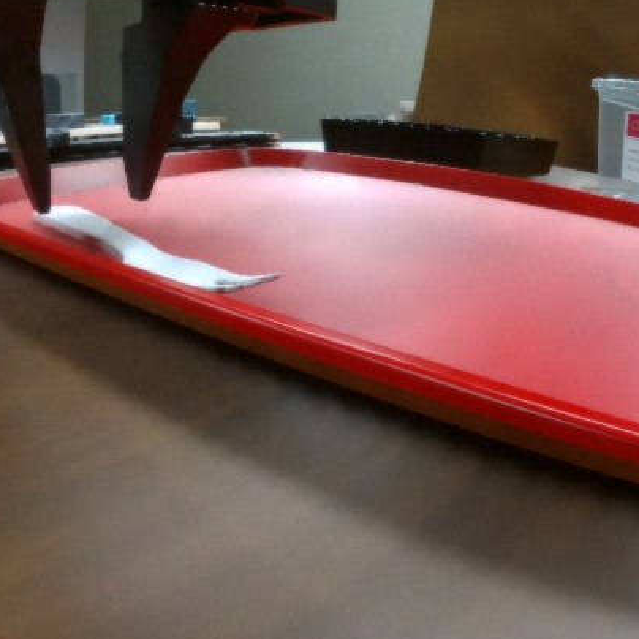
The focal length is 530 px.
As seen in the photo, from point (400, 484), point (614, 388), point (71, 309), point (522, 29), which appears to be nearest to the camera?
point (400, 484)

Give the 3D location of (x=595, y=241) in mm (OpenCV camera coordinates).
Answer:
(138, -38, 237)

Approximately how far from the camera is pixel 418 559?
65 mm

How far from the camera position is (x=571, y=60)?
71.0 cm

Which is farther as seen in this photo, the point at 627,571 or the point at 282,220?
the point at 282,220

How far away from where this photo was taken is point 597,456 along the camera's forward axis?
0.072 meters

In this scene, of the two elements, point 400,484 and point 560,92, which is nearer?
point 400,484

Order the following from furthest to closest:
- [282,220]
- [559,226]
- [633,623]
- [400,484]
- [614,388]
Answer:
[559,226] > [282,220] > [614,388] > [400,484] > [633,623]

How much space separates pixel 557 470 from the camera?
3.27 inches

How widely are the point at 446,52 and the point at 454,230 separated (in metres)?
0.789

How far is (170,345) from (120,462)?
0.145 ft

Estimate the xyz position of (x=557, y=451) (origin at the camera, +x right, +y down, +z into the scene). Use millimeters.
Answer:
(39, 22, 78)

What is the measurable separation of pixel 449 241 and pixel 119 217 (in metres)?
0.145

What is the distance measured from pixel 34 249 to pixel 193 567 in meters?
0.104

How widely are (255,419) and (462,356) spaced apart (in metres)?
0.048

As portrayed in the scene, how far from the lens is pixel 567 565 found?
6.3 cm

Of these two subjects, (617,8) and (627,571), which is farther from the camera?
(617,8)

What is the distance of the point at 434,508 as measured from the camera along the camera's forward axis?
2.95 inches

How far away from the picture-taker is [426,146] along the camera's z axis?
1.437 ft

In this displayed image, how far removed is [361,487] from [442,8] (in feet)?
3.240

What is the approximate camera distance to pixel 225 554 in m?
0.064

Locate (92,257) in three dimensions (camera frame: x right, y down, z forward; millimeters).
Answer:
(-54, -14, 116)

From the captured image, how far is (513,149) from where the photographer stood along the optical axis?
1.554 ft
